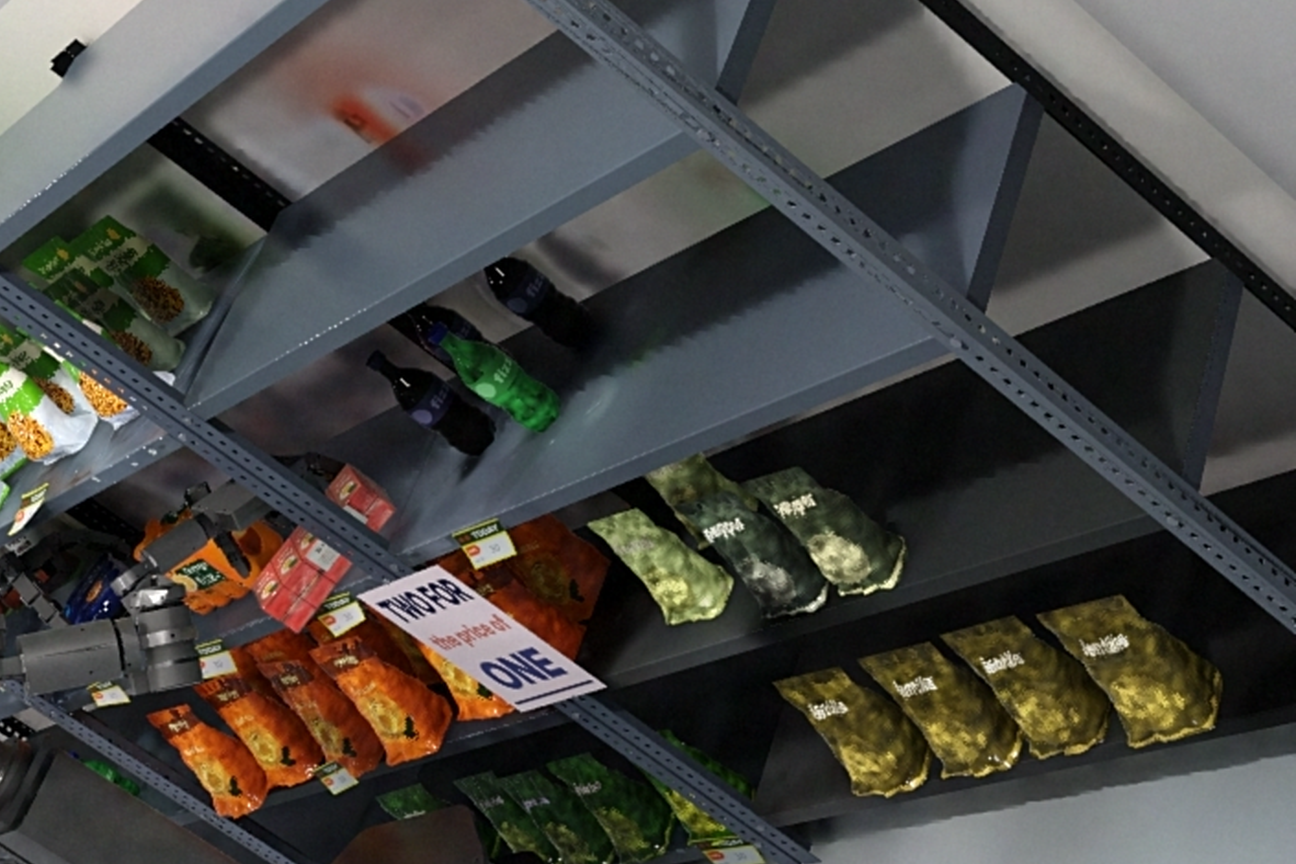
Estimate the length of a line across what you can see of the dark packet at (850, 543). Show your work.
Real size: about 20.6 cm
Opposite edges: (784, 470), (891, 588)
Size in pixels = sqrt((891 - 784)^2 + (588 - 470)^2) = 159 px
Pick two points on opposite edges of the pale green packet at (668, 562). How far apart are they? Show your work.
Real size: about 19.6 cm
Opposite edges: (627, 511), (713, 617)
Size in pixels = sqrt((713 - 627)^2 + (617 - 511)^2) = 136 px
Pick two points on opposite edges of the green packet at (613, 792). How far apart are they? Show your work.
Real size: about 21.2 cm
Opposite edges: (585, 753), (661, 856)
Size in pixels = sqrt((661 - 585)^2 + (856 - 753)^2) = 128 px
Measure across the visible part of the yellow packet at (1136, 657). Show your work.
Real size: about 21.3 cm
Opposite edges: (1097, 601), (1192, 735)
Size in pixels = sqrt((1192 - 1097)^2 + (735 - 601)^2) = 164 px
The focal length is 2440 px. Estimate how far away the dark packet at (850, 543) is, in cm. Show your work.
Distance from the camera = focal length * real size / size in pixels = 2440 * 20.6 / 159 = 316.1 cm
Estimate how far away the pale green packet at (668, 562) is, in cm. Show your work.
Distance from the camera = focal length * real size / size in pixels = 2440 * 19.6 / 136 = 351.6 cm
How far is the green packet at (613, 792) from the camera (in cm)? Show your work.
Distance from the camera = focal length * real size / size in pixels = 2440 * 21.2 / 128 = 404.1 cm
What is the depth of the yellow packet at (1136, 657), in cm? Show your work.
Distance from the camera = focal length * real size / size in pixels = 2440 * 21.3 / 164 = 316.9 cm
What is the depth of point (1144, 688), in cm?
307.6
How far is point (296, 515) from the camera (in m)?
3.511
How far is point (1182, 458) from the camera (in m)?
2.779
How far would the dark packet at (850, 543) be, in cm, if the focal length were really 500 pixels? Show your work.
Distance from the camera = focal length * real size / size in pixels = 500 * 20.6 / 159 = 64.8 cm
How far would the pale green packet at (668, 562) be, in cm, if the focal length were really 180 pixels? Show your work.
Distance from the camera = focal length * real size / size in pixels = 180 * 19.6 / 136 = 25.9 cm
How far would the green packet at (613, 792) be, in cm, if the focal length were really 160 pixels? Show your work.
Distance from the camera = focal length * real size / size in pixels = 160 * 21.2 / 128 = 26.5 cm
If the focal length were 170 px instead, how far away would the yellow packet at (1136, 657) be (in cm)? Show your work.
Distance from the camera = focal length * real size / size in pixels = 170 * 21.3 / 164 = 22.1 cm
